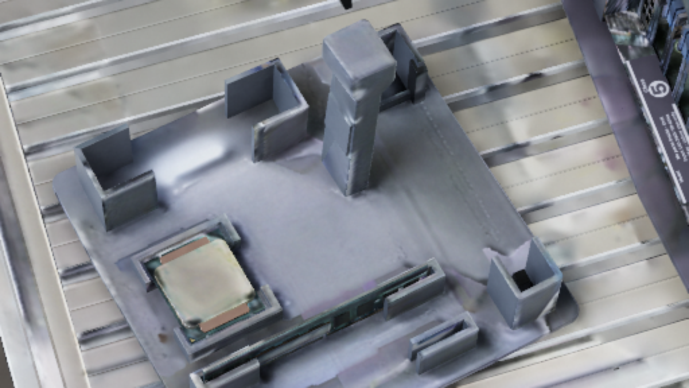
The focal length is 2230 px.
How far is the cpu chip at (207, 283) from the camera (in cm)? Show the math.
Actual span ≈ 4.5 cm
Endpoints: (168, 307), (240, 264)
Apparent span = √((240 - 168)² + (307 - 264)²) = 84 px
Distance = focal length · actual span / apparent span = 2230 · 4.5 / 84 = 119.5 cm
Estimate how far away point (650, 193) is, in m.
1.22
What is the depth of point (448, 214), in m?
1.23
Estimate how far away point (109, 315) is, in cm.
120.2
